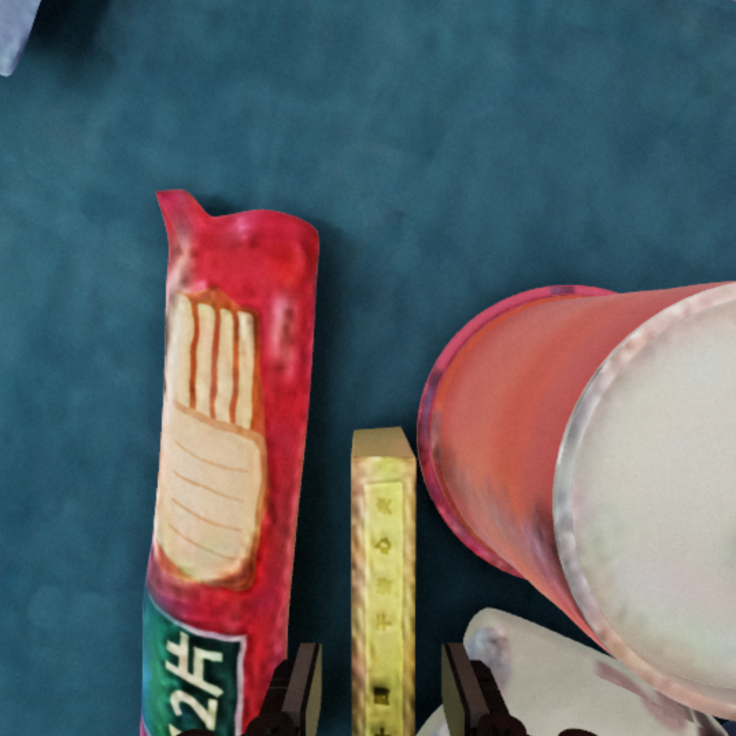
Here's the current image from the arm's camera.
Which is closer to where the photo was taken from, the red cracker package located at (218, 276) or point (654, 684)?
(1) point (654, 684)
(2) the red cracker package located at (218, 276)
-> (1)
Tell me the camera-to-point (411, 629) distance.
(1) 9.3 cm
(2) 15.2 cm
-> (2)
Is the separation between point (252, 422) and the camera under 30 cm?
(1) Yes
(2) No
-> (1)
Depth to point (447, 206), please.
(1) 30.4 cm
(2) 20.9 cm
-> (2)
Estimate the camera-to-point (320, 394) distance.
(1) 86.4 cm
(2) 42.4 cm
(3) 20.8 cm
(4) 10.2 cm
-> (3)
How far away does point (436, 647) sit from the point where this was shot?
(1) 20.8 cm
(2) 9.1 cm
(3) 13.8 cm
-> (1)
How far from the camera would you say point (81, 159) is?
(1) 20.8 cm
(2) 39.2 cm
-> (1)
